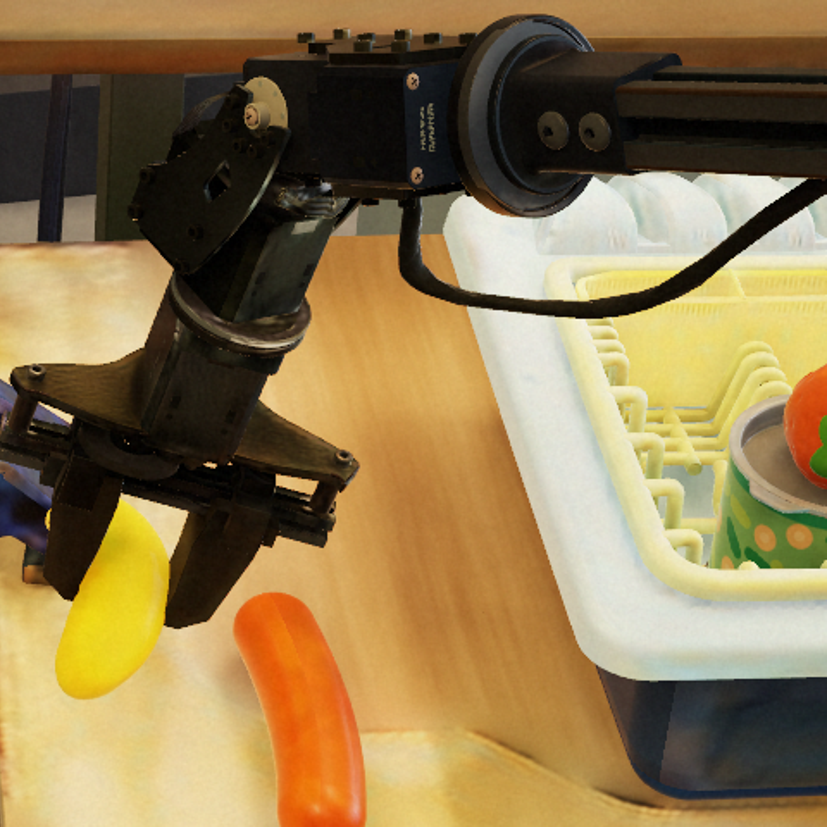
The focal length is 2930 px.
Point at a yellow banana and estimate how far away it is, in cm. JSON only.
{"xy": [100, 646], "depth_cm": 83.0}
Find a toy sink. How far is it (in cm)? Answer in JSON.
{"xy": [674, 681], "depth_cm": 86.6}
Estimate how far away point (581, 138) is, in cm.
67.2
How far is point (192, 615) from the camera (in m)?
0.85
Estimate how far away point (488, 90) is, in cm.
68.5
